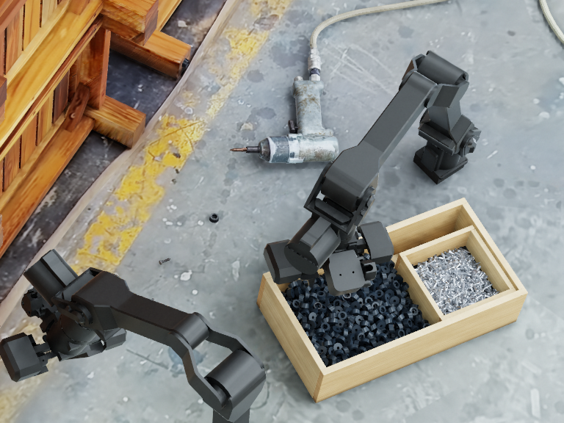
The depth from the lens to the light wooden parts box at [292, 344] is 3.24 m.
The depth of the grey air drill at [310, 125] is 3.49 m.
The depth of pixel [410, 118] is 3.05 m.
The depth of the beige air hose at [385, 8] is 3.69 m.
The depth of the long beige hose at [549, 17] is 3.72 m.
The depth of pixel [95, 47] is 3.32 m.
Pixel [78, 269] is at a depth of 3.32 m.
